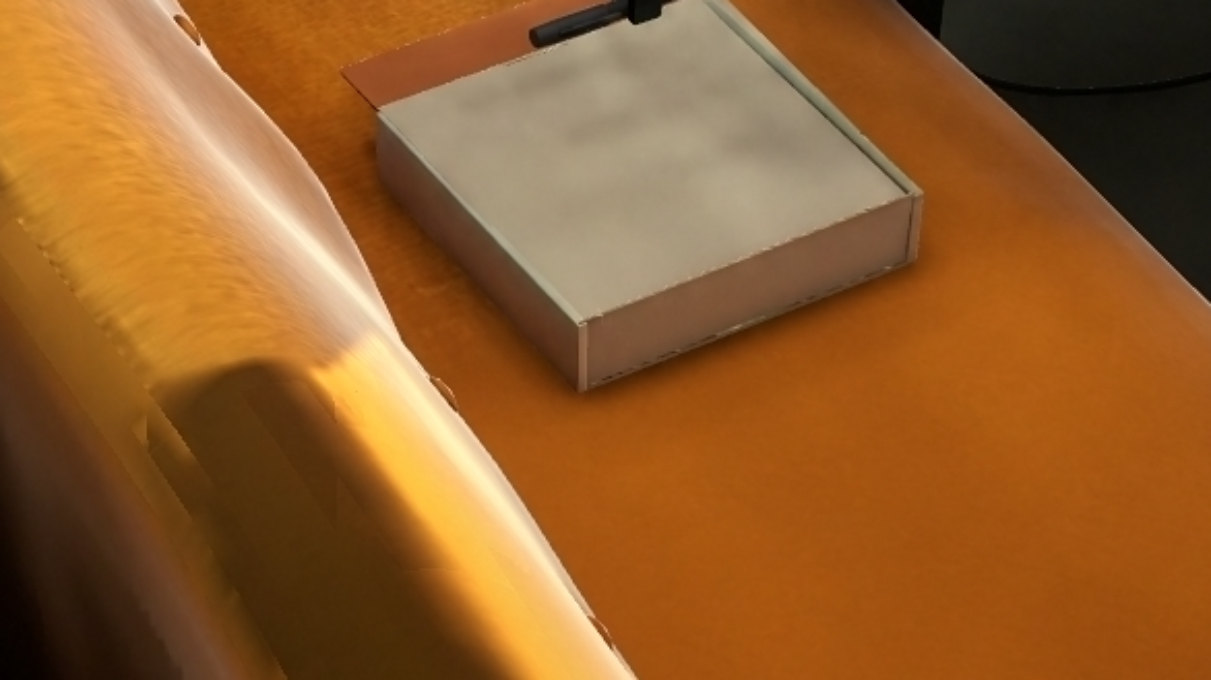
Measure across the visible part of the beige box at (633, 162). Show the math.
Actual size ≈ 26.0 cm
Edge pixels: (434, 241), (818, 90)
Apparent size = √((818 − 434)² + (241 − 90)²) = 413 px
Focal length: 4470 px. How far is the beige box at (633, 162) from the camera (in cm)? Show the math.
Distance from the camera = focal length × actual size / apparent size = 4470 × 26.0 / 413 = 281.4 cm
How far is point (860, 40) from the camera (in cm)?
294.1
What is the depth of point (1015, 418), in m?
2.614
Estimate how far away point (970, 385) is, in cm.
263.8
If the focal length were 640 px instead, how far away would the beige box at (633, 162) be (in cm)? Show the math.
Distance from the camera = focal length × actual size / apparent size = 640 × 26.0 / 413 = 40.3 cm
